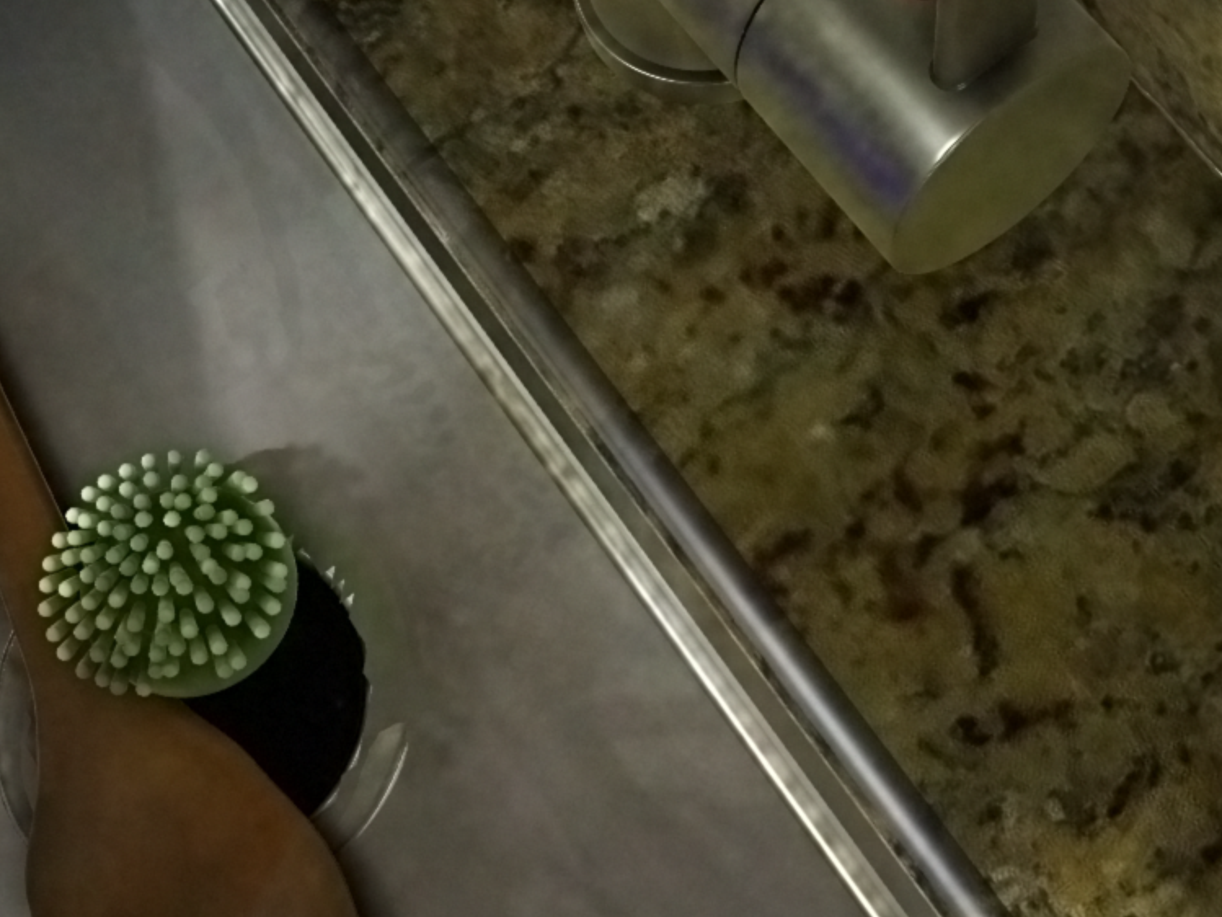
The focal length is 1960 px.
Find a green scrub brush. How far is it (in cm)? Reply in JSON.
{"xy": [163, 601], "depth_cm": 49.0}
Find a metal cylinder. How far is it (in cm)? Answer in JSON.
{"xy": [911, 84], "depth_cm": 28.3}
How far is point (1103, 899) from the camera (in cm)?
32.4
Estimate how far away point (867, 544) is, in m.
0.348
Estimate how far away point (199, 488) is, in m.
0.499
